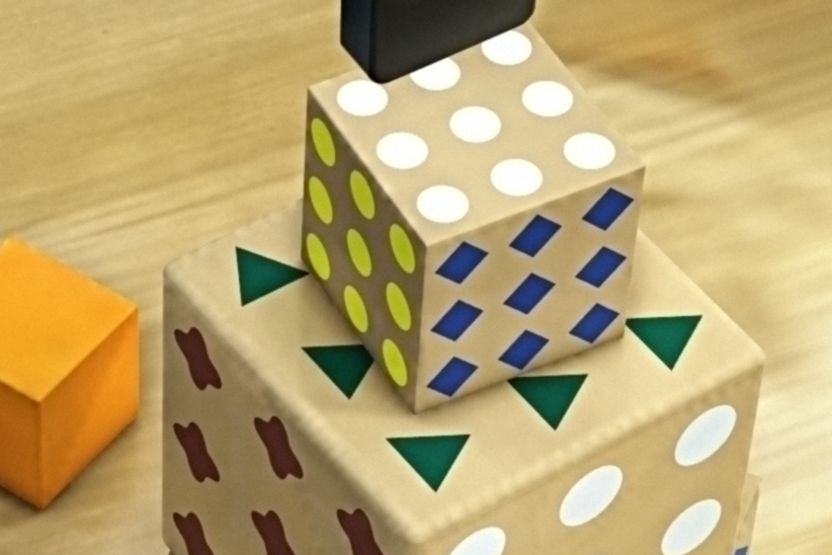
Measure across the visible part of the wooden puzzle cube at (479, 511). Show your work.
Real size ~ 7.4 cm
Opposite edges: (161, 483), (735, 535)
Size in pixels = sqrt((735 - 161)**2 + (535 - 483)**2) = 576 px
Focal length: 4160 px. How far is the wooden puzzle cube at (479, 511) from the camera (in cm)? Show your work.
Distance from the camera = focal length * real size / size in pixels = 4160 * 7.4 / 576 = 53.4 cm
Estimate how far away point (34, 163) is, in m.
0.70
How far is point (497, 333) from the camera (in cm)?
49.3
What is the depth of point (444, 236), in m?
0.48
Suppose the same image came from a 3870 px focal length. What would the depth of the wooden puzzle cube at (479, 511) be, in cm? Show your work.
Distance from the camera = focal length * real size / size in pixels = 3870 * 7.4 / 576 = 49.7 cm
